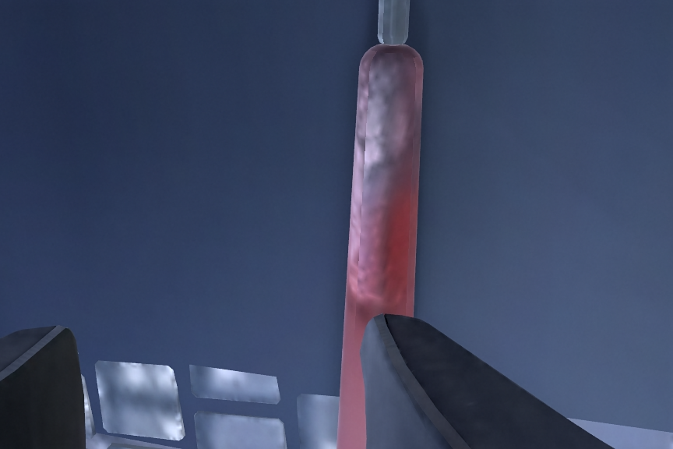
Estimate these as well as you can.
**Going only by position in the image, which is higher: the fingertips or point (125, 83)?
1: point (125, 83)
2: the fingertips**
1

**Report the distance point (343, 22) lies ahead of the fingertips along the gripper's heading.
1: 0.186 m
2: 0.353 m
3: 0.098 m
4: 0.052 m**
4

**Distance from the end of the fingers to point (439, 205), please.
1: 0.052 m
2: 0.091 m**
1

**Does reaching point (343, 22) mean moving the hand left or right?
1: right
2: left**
1

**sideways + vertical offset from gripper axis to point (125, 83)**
0.018 m to the left; 0.008 m up

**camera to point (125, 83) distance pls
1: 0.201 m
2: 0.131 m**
2

